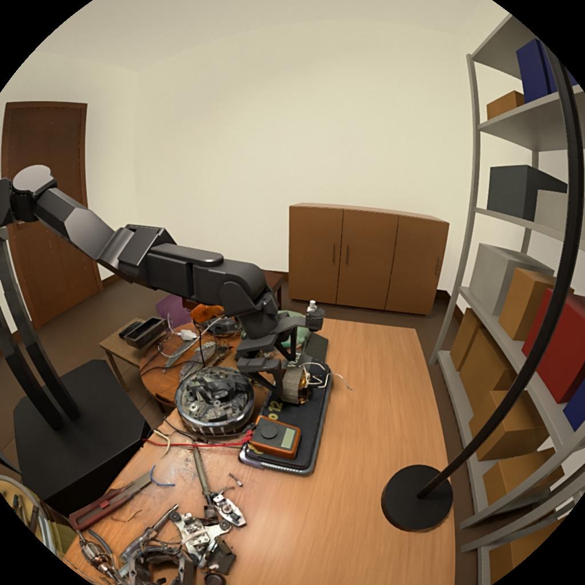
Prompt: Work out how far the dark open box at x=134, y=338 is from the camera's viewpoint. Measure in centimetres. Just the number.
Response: 87.0

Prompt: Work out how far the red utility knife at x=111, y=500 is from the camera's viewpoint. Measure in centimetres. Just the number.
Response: 20.8

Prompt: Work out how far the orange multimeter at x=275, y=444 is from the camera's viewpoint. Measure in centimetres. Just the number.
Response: 32.2

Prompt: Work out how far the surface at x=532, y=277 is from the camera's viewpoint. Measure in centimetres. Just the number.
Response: 54.8

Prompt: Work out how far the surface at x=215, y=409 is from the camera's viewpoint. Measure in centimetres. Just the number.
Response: 36.5

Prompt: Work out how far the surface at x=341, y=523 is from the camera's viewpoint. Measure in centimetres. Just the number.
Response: 23.6

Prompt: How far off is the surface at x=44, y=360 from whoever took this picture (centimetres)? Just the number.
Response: 48.2

